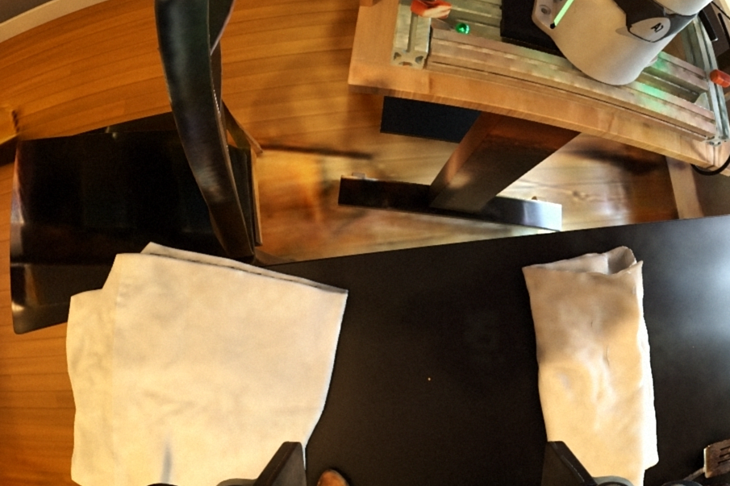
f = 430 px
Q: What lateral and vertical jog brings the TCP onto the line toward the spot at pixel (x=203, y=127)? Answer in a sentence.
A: Lining up the fingers on the spot at pixel (x=203, y=127) means moving them 140 mm to the left and 160 mm up.
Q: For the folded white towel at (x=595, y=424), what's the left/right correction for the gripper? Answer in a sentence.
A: Compared with the fingertips, the folded white towel at (x=595, y=424) sits off to the side by 179 mm to the right.
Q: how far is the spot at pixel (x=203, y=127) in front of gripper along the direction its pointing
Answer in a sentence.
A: The remaining forward travel before the fingers are even with the spot at pixel (x=203, y=127) is 95 mm.
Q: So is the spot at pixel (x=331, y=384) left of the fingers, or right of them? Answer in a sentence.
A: In this image, the spot at pixel (x=331, y=384) sits on the gripper's left.
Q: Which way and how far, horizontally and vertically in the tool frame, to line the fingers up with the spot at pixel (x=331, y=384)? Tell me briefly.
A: Move 84 mm to the left and 48 mm down.
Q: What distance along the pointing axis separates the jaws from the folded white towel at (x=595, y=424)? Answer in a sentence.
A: Measured along the approach axis, the fingertips are short of the folded white towel at (x=595, y=424) by 226 mm.
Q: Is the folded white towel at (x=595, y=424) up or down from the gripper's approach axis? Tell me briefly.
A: You'd move down.
